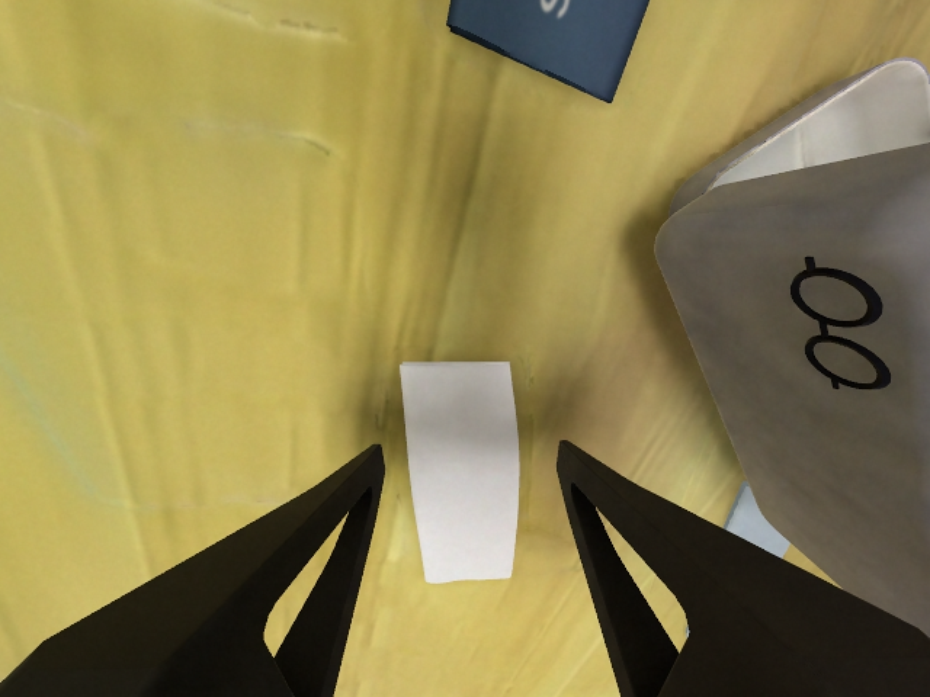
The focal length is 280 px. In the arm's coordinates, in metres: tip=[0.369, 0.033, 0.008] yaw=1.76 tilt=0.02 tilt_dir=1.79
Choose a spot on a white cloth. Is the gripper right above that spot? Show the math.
White cloth: at (458, 478)
Going straight down, the gripper lands at: (468, 419)
Error right in the image ~ -0.006 m
Error up in the image ~ -0.038 m
Image right, in the arm's axes = (cos(yaw), sin(yaw)) = (cos(1.76), sin(1.76)) = (-0.188, 0.982)
Image up, in the arm's axes = (-sin(yaw), cos(yaw)) = (-0.982, -0.188)
Move = error right * image right + error up * image up = -0.006 * (-0.188, 0.982) + (-0.038) * (-0.982, -0.188) = (0.038, 0.001) m
Goal = tip + move = (0.369, 0.033) + (0.038, 0.001) = (0.407, 0.034) m
Length of the move = sqrt(0.038**2 + 0.001**2) = 0.038 m
Lined up (within 0.02 m)? 0.038 >= 0.02, so no
